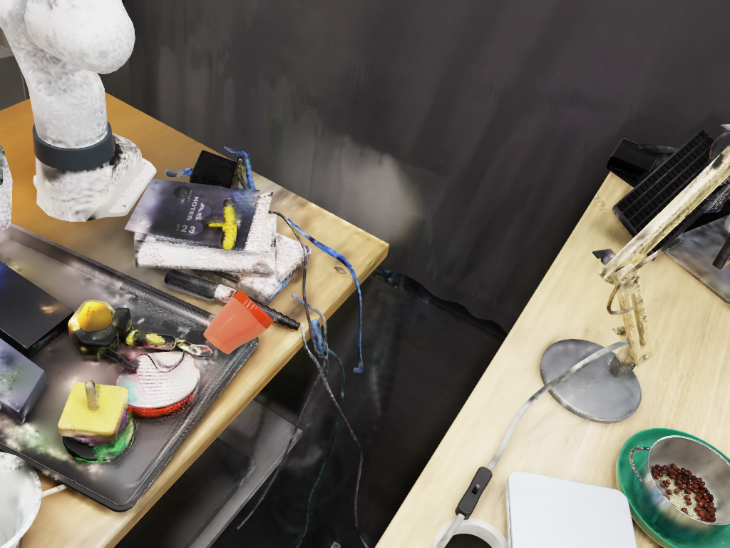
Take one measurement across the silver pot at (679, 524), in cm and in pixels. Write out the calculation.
Real size ~ 12.6 cm
Edge pixels: (679, 436), (679, 539)
Apparent size = 539 - 436 = 103 px
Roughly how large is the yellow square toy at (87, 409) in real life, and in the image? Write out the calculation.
Real size ~ 7.1 cm
Edge pixels: (64, 405), (122, 417)
Apparent size = sqrt((122 - 64)**2 + (417 - 405)**2) = 59 px
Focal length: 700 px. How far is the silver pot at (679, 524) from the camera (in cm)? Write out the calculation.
Depth = focal length * real size / apparent size = 700 * 12.6 / 103 = 85.6 cm
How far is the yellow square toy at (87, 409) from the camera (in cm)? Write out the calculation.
Depth = focal length * real size / apparent size = 700 * 7.1 / 59 = 84.2 cm
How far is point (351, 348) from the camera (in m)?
2.036
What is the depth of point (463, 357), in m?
2.085
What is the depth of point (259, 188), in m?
1.353
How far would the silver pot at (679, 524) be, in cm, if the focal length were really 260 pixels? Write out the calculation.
Depth = focal length * real size / apparent size = 260 * 12.6 / 103 = 31.8 cm
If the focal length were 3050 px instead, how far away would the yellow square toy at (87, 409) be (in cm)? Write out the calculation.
Depth = focal length * real size / apparent size = 3050 * 7.1 / 59 = 367.0 cm
